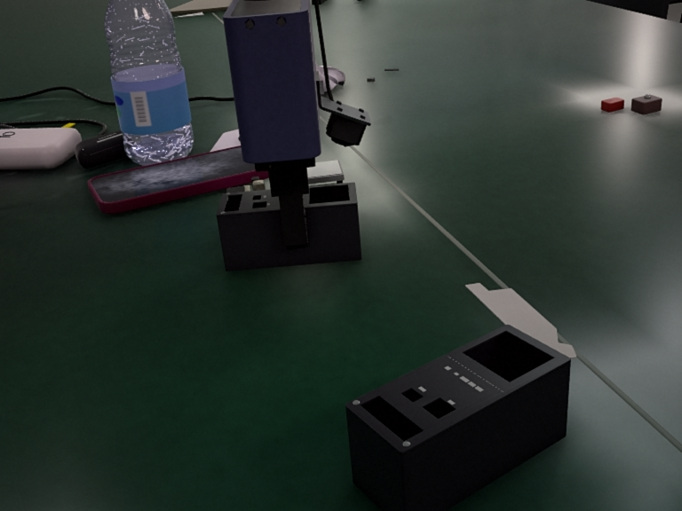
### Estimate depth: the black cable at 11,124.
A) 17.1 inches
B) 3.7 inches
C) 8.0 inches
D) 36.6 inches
D

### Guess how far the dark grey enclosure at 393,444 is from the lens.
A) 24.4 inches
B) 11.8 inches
B

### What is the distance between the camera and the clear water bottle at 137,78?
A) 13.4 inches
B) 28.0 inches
B

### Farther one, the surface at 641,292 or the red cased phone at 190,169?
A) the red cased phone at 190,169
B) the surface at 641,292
A

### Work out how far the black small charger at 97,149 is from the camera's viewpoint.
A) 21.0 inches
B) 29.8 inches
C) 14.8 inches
B

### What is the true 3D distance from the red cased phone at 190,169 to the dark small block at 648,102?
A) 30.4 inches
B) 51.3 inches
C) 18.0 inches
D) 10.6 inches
C

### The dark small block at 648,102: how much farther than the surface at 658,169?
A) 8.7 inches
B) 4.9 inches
B

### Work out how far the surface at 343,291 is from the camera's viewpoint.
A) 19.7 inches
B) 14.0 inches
A

